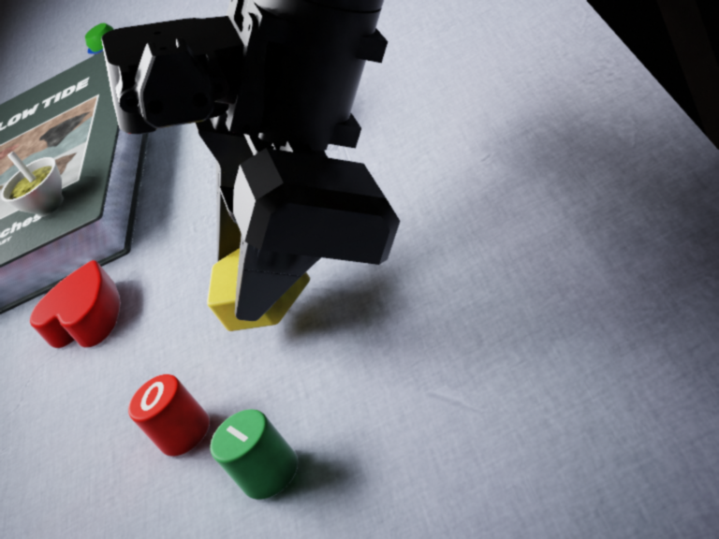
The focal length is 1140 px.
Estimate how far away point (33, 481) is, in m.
0.587
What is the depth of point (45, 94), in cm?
88.6
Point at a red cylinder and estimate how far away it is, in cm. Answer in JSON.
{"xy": [161, 403], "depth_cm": 53.1}
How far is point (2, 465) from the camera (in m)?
0.610
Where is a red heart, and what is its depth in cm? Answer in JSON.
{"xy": [57, 313], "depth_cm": 65.6}
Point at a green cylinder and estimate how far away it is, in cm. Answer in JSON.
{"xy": [264, 459], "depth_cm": 48.4}
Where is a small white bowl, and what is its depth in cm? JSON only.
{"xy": [46, 183], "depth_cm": 71.0}
